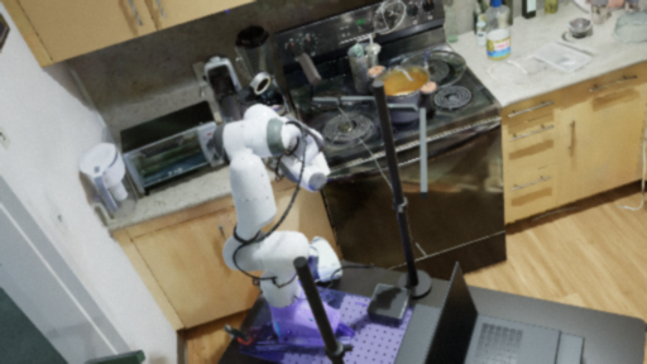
farther from lens, the point at (x=530, y=269) or the water filter pitcher @ (x=124, y=205):
The point at (x=530, y=269).
the drawer @ (x=518, y=151) camera depth:
2.70 metres.
the cabinet door @ (x=603, y=134) distance to camera:
2.75 metres.
distance from the water filter pitcher @ (x=124, y=205) to the cabinet door @ (x=603, y=134):
2.10 metres.
distant one of the point at (x=247, y=206), the point at (x=640, y=114):
The point at (x=640, y=114).
the point at (x=12, y=250) depth value:
1.87 metres.
